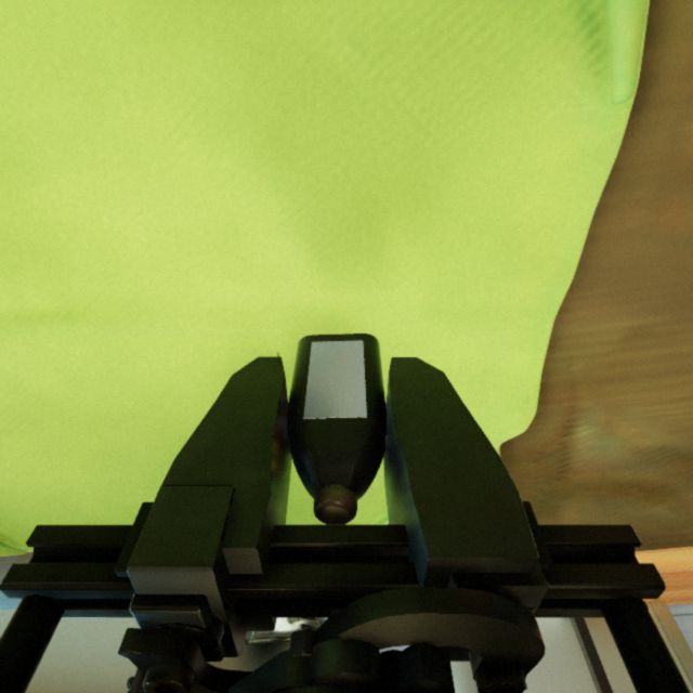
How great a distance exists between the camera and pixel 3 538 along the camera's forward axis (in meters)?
0.217

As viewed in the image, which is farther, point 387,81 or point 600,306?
point 600,306

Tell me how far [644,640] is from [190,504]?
67 mm

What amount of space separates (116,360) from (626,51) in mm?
165

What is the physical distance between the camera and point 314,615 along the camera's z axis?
7.0 centimetres

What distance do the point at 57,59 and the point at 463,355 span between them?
136mm

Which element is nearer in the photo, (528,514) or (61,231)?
(528,514)

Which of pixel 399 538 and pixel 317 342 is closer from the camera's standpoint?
pixel 399 538

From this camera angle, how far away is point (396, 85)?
104mm

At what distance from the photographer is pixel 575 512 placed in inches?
8.48

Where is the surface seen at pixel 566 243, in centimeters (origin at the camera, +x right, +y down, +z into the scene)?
(6.3, -3.0, 12.8)

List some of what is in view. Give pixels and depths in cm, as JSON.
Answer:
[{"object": "black bottle", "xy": [321, 422], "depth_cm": 9.0}]

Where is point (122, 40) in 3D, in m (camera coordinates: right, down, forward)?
(-0.049, -0.067, 0.098)

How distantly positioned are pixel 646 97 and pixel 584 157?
18 millimetres

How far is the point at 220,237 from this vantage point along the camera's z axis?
0.126 m

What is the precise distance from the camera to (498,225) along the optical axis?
12.5 centimetres

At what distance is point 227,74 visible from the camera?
0.102m

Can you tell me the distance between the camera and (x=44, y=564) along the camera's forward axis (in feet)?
0.222
